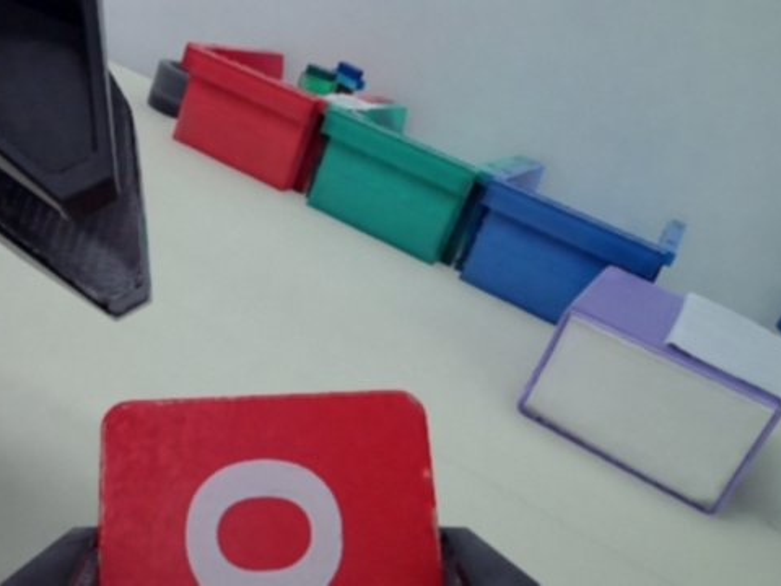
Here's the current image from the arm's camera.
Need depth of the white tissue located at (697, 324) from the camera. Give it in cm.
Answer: 43.0 centimetres
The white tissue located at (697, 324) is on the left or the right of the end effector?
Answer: Right
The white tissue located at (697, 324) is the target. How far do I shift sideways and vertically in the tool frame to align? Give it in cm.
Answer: Right: 21.3 centimetres / down: 16.6 centimetres
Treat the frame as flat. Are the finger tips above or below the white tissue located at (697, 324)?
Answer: Below
